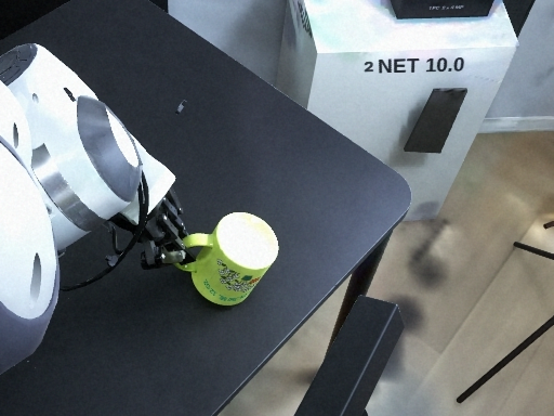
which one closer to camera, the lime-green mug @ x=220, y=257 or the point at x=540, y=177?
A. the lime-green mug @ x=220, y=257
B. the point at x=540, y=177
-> A
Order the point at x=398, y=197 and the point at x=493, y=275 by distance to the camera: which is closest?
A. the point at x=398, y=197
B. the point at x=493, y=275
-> A
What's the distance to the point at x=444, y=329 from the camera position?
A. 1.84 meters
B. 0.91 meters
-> A
